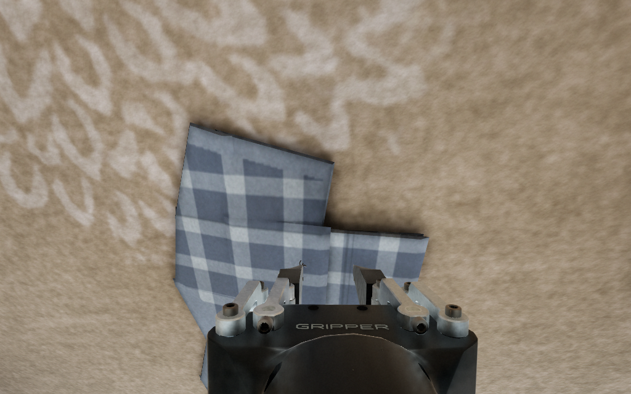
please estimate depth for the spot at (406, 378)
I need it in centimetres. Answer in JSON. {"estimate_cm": 7.2}
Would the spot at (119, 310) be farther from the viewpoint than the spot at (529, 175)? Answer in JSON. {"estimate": true}
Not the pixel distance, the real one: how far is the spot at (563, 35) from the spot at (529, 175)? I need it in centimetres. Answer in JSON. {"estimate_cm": 7.9}
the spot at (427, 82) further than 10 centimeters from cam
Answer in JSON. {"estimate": true}
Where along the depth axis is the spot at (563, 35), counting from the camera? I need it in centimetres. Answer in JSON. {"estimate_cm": 16.4}
